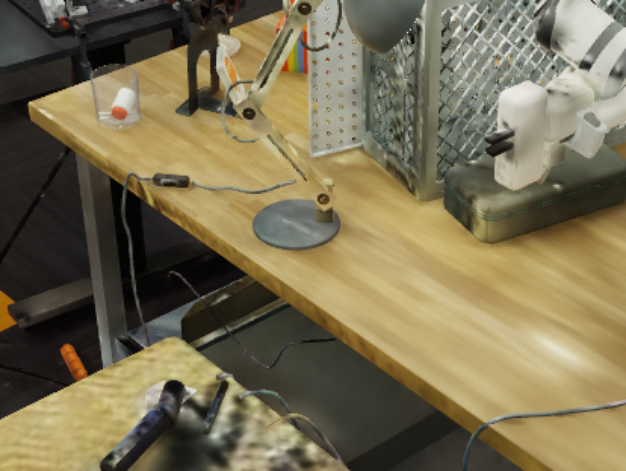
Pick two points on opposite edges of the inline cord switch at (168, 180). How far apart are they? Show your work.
Physical span ≈ 6.7 cm
Endpoints: (152, 179), (190, 182)
Span in the image = √((190 − 152)² + (182 − 179)²) = 38 px
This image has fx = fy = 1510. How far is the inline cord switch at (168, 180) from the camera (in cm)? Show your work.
Depth = focal length × physical span ÷ span in the image = 1510 × 6.7 ÷ 38 = 266.2 cm
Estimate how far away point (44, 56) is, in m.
3.11
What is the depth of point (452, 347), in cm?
233.0
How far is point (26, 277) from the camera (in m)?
3.74
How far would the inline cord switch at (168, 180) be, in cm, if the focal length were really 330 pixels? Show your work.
Depth = focal length × physical span ÷ span in the image = 330 × 6.7 ÷ 38 = 58.2 cm
